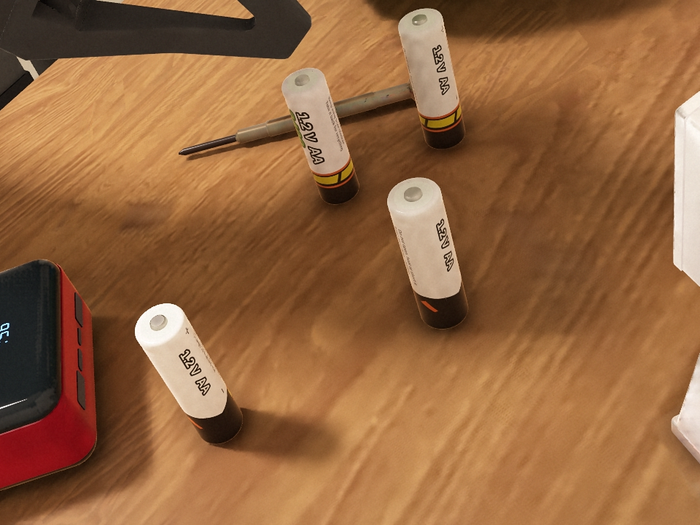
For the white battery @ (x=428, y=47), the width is 1.4 centimetres.
